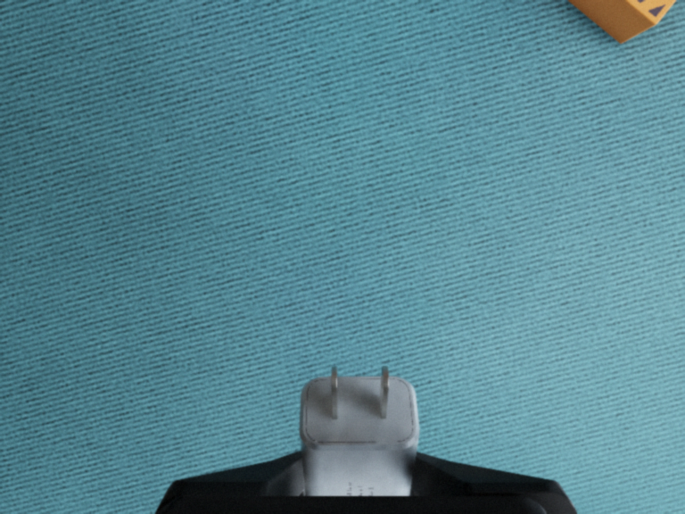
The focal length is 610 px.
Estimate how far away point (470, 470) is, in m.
0.13
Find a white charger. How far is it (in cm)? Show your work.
Pixel: (355, 442)
Edges: (298, 431), (418, 431)
Size in pixels = 418 - 298 = 120 px
Actual size ≈ 3.1 cm
Depth = focal length * actual size / size in pixels = 610 * 3.1 / 120 = 15.8 cm
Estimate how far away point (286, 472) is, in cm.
13.9
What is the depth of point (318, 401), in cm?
16.3
